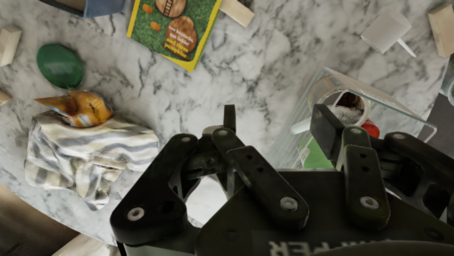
Moving straight along its axis, the tool tip reaches the level of the white scoop after 21.9 cm.
The in-plane displacement between the gripper axis and the white scoop amounts to 20.7 cm to the right and 3.2 cm up.
In this image, the spot at column 104, row 84 sits on the gripper's left.
The separation between the fingertips and the spot at column 245, row 48 measures 28.1 cm.
Distance from the fingertips to the spot at column 242, row 112: 31.2 cm.
